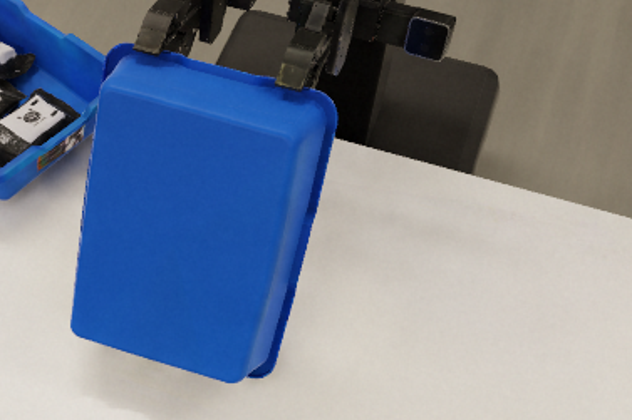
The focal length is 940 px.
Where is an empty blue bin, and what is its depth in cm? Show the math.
Position in the image: (250, 158)
Edge pixels: (154, 361), (227, 68)
Span in the image = sqrt((227 - 154)^2 + (361 - 68)^2) = 302 px
Real span: about 29.8 cm
Distance from the camera = focal length * real span / span in the image = 940 * 29.8 / 302 = 92.8 cm
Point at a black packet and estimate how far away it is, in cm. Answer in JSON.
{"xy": [7, 66], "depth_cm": 124.8}
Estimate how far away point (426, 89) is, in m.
1.90
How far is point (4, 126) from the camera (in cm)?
118.2
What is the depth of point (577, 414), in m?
1.01
